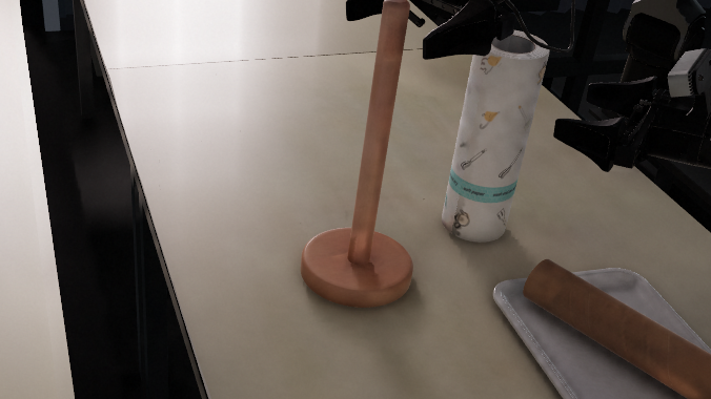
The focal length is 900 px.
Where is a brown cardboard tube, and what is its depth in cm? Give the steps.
Pixel: (689, 378)
Endpoints: (615, 353), (640, 313)
Apparent size = √((640 - 615)² + (353 - 313)²) = 47 px
Real size ≈ 5.0 cm
Depth = focal length · real size / apparent size = 900 · 5.0 / 47 = 95.7 cm
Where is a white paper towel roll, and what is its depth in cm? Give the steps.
Pixel: (500, 154)
Endpoints: (465, 240), (517, 30)
Apparent size = √((517 - 465)² + (240 - 30)²) = 216 px
Real size ≈ 25.6 cm
Depth = focal length · real size / apparent size = 900 · 25.6 / 216 = 106.7 cm
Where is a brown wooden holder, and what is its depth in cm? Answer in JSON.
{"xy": [338, 265], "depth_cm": 101.4}
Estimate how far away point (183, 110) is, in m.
1.327
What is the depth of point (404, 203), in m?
1.172
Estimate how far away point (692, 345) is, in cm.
90.0
